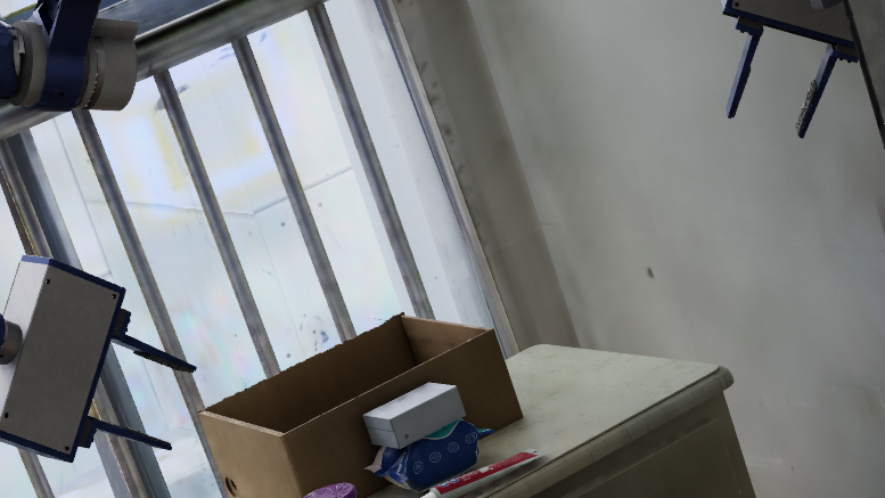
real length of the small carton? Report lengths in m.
0.10 m
